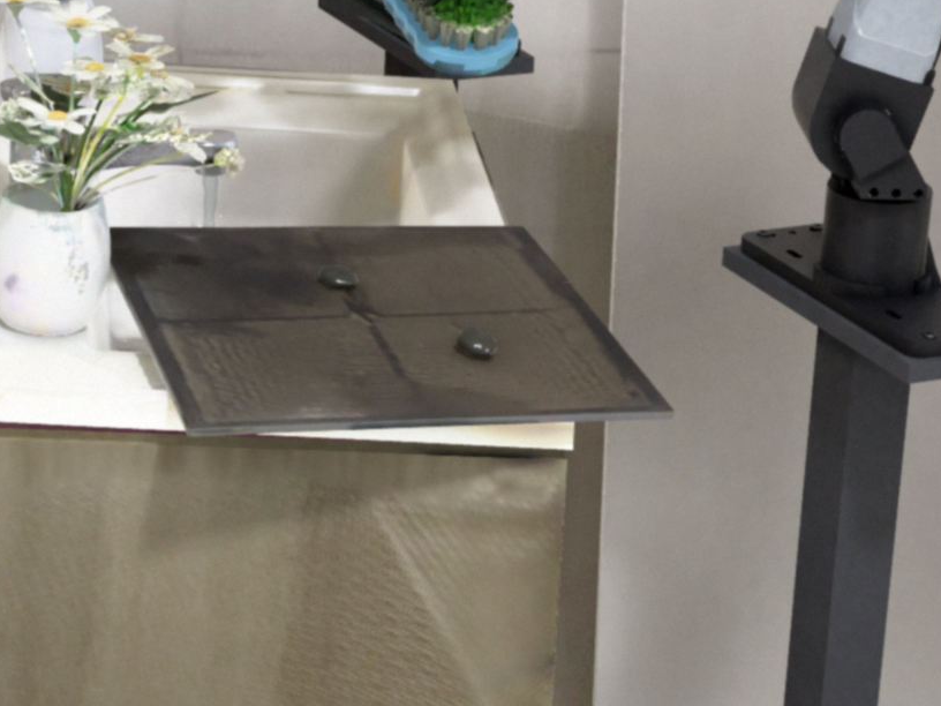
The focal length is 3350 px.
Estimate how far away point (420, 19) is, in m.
2.02
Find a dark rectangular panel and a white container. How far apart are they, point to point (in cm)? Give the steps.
Dark rectangular panel: pixel (362, 363), depth ≈ 187.1 cm
White container: pixel (51, 260), depth ≈ 188.1 cm
Difference in the image plane ≈ 18.4 cm
Depth difference = 188.1 - 187.1 = 1.0 cm
Total distance = √(difference in the image plane² + depth difference²) = √(18.4² + 1.0²) = 18.4 cm
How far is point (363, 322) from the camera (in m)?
1.93
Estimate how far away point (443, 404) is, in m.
1.83
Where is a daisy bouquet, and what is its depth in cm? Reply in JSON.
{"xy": [59, 96], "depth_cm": 196.1}
